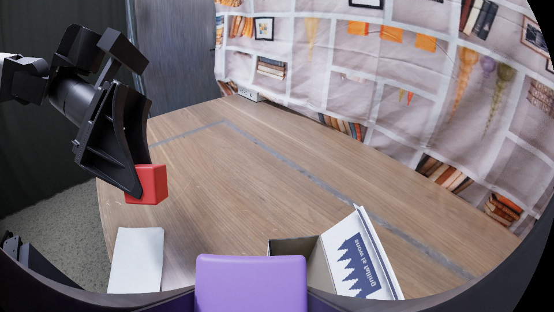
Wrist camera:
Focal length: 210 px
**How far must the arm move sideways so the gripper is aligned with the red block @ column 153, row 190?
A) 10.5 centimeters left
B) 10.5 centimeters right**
A

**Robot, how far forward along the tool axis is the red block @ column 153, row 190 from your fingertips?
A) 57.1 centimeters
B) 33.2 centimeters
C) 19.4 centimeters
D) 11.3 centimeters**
D

